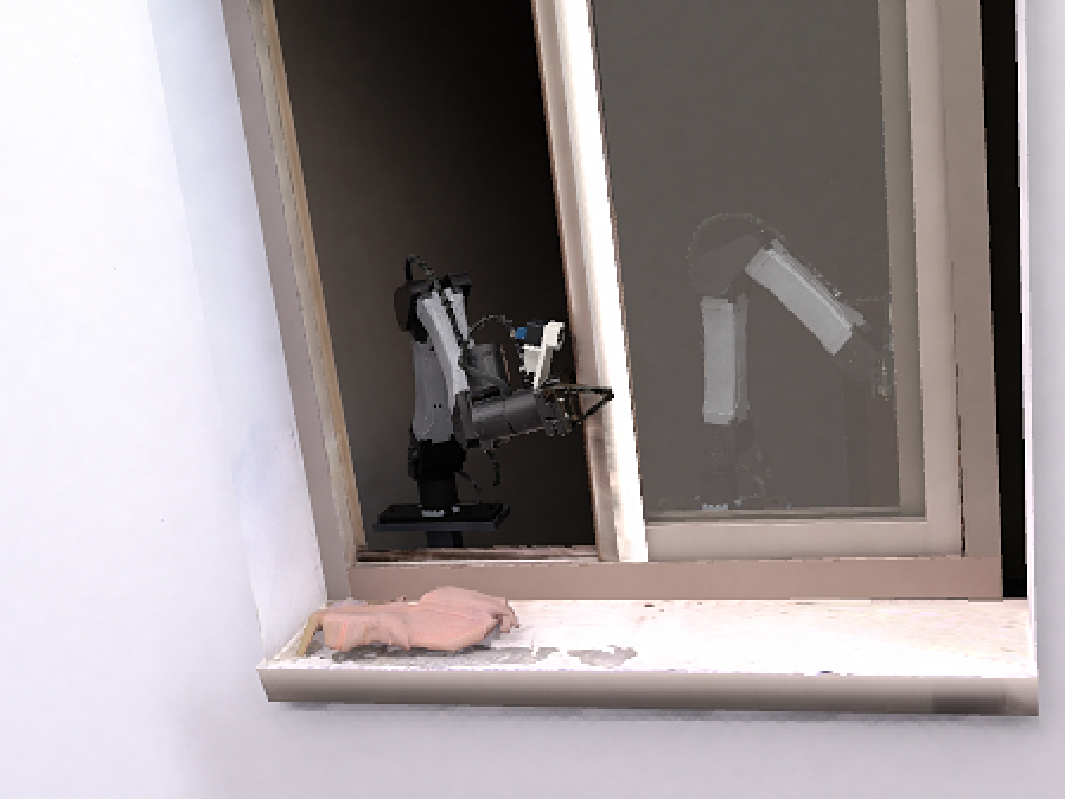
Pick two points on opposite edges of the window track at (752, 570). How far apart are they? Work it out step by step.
Physical size ~ 87.1 cm
Opposite edges: (348, 578), (998, 566)
Apparent size = sqrt((998 - 348)**2 + (578 - 566)**2) = 650 px
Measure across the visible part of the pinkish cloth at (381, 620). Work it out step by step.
Physical size ~ 27.2 cm
Opposite edges: (308, 623), (516, 616)
Apparent size = sqrt((516 - 308)**2 + (623 - 616)**2) = 208 px
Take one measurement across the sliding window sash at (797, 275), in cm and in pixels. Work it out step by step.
Physical size ~ 44.4 cm
Opposite edges: (588, 285), (953, 269)
Apparent size = sqrt((953 - 588)**2 + (285 - 269)**2) = 365 px
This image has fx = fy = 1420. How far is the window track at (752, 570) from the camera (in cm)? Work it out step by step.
Distance from the camera = focal length * physical size / apparent size = 1420 * 87.1 / 650 = 190.3 cm
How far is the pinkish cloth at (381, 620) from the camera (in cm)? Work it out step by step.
Distance from the camera = focal length * physical size / apparent size = 1420 * 27.2 / 208 = 185.7 cm
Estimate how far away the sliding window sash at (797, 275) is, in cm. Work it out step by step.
Distance from the camera = focal length * physical size / apparent size = 1420 * 44.4 / 365 = 172.7 cm
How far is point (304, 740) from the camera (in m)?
1.887
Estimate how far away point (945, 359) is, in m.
1.704
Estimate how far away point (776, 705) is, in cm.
167.7
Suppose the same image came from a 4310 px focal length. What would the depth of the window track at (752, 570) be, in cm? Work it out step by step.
Distance from the camera = focal length * physical size / apparent size = 4310 * 87.1 / 650 = 577.5 cm
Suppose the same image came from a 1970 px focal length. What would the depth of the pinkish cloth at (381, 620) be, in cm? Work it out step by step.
Distance from the camera = focal length * physical size / apparent size = 1970 * 27.2 / 208 = 257.6 cm
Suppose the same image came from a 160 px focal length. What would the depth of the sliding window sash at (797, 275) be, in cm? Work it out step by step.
Distance from the camera = focal length * physical size / apparent size = 160 * 44.4 / 365 = 19.5 cm
